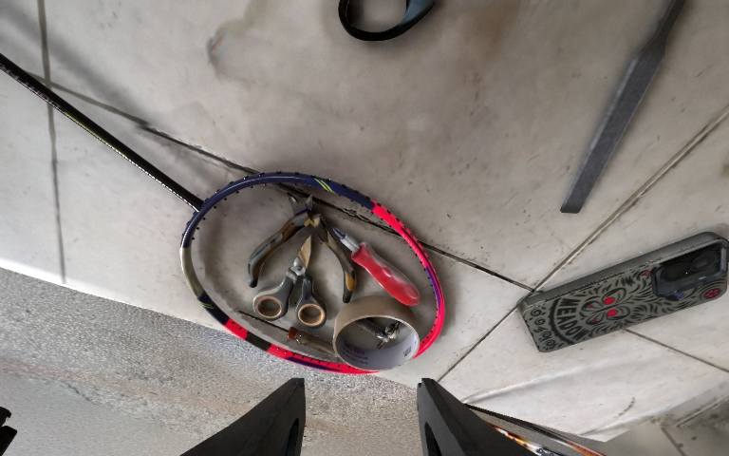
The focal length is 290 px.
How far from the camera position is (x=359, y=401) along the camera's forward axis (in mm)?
1000

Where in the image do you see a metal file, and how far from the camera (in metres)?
[653,48], 0.163 metres

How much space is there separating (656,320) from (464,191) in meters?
0.256

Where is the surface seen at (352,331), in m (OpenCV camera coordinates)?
(-0.012, 0.107, 0.300)

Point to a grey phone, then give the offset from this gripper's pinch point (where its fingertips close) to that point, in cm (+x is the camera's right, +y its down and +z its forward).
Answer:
(646, 296), offset (25.0, 0.4, 15.6)

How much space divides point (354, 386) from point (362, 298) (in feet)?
2.683

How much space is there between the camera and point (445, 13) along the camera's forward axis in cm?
16.2

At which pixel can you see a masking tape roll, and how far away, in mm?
[364, 362], 299 mm

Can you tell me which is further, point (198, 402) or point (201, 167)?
point (198, 402)

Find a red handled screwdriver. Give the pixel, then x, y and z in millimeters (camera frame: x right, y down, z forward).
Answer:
[384, 269], at (17, 34, 238)

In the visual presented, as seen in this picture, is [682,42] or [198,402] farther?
[198,402]

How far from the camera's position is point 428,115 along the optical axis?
7.46 inches

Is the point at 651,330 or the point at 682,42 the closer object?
the point at 682,42

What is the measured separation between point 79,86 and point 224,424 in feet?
4.017

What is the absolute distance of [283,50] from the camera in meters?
0.171

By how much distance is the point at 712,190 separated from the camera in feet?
0.706

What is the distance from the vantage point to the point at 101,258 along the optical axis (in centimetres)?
25.3

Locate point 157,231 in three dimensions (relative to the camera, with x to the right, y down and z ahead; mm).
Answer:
(-171, 3, 238)

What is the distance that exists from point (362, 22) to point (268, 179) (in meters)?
0.110

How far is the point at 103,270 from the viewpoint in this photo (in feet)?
0.853

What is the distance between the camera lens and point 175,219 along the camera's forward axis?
0.233 metres
